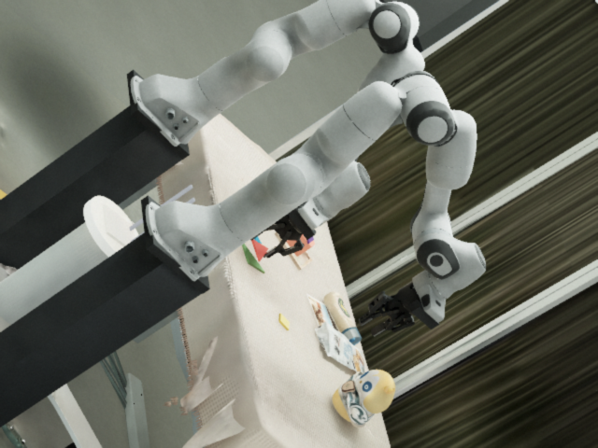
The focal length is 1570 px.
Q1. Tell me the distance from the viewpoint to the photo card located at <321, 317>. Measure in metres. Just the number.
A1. 4.25

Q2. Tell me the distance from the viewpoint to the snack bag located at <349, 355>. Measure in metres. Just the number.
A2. 4.18

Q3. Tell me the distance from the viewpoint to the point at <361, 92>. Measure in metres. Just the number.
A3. 3.52

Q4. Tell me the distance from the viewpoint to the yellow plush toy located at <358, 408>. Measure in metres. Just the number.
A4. 3.92

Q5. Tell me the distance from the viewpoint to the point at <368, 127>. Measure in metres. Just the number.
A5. 3.50

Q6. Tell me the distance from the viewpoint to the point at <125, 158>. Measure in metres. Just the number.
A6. 4.05

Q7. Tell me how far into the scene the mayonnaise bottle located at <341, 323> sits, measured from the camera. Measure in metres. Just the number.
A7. 4.28

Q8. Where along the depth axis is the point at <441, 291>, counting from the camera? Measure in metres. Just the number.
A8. 3.79

